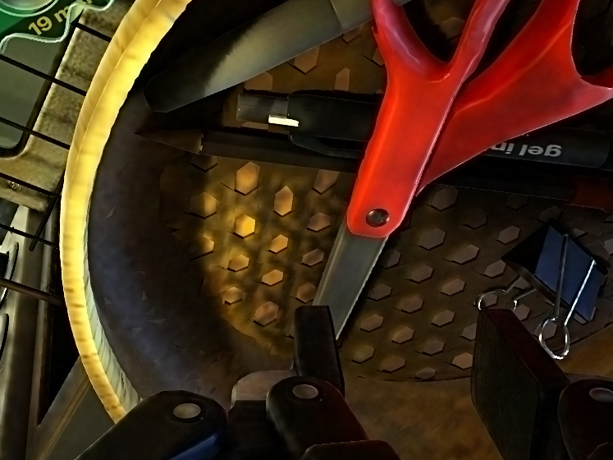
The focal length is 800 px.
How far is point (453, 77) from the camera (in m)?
0.197
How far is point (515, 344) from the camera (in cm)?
14.8
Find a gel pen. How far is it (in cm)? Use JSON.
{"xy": [602, 151], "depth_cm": 21.8}
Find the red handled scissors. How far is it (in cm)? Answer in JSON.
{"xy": [487, 113], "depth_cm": 20.2}
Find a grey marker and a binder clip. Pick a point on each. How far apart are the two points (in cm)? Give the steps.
Grey marker: pixel (327, 7), depth ≈ 18.8 cm
Binder clip: pixel (560, 277), depth ≈ 25.8 cm
Gap in the image plane ≈ 10.4 cm
Depth gap = 25.8 - 18.8 = 7.0 cm
Total distance = √(gap in the image plane² + depth gap²) = √(10.4² + 7.0²) = 12.5 cm
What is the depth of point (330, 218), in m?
0.247
